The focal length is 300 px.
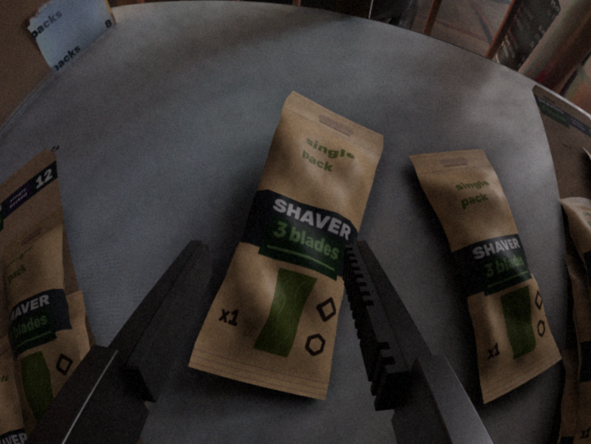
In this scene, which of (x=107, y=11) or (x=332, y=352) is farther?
(x=107, y=11)

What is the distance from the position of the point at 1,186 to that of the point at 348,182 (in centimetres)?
29.1

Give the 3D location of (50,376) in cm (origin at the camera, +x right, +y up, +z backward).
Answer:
(-12.2, -7.7, -10.0)

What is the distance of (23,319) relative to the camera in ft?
0.357

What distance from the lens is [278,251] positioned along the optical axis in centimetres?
13.2

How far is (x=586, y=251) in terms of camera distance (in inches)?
5.55

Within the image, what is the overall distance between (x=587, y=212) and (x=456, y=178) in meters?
0.132

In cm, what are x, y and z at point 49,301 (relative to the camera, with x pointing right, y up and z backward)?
(-13.2, -4.3, -12.0)

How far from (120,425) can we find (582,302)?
241 mm

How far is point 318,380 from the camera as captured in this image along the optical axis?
128 mm

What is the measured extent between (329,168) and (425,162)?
70 millimetres

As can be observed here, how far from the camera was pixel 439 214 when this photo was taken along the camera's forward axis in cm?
16.0

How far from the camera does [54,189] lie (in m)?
0.174

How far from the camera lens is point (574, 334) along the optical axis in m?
0.133

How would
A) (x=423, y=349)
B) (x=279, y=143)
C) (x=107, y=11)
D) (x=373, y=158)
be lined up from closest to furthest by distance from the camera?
(x=423, y=349) → (x=279, y=143) → (x=373, y=158) → (x=107, y=11)

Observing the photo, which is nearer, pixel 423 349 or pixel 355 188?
pixel 423 349

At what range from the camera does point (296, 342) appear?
12.7cm

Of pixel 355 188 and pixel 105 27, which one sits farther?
pixel 105 27

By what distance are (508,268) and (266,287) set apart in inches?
5.06

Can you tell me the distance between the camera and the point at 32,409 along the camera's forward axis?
0.281ft

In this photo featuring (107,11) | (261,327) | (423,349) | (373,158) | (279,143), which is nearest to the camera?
(423,349)

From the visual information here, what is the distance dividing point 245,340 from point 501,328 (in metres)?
0.134

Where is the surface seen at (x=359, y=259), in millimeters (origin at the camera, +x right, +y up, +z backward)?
(18, -11, -85)
